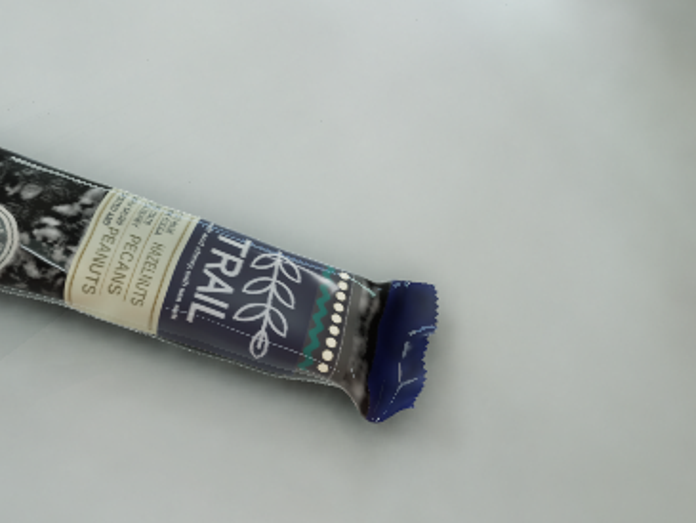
I'd like the distance from the camera to the spot at pixel <452, 264>. Report lengths in inches.
Answer: 7.3
If I'm looking through this camera, how far away is the spot at pixel <170, 262> (inches)?
Answer: 5.2
Depth to the spot at pixel <683, 386>, please. Report lengths in inches.
Answer: 7.5
Quick one: depth of the spot at pixel <569, 176> (inches)?
Answer: 8.9
So how far away from us is the spot at pixel <422, 134> in this picture (inches)?
Answer: 8.4
Is the spot at pixel <142, 138> more remote from the camera than the spot at pixel <683, 199>?
Answer: No.
